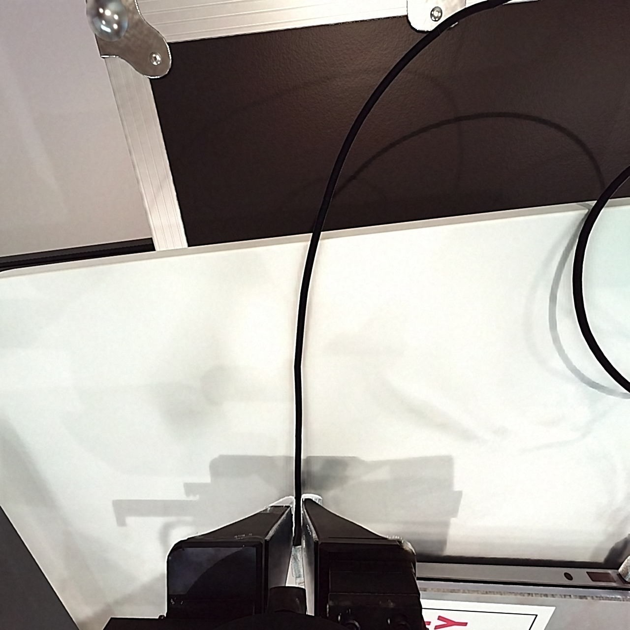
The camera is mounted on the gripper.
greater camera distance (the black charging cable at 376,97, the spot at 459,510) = spot at 459,510
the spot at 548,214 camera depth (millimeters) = 140
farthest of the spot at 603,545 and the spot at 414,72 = spot at 414,72
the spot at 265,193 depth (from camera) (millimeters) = 315
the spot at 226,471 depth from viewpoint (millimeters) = 192
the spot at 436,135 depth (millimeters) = 296
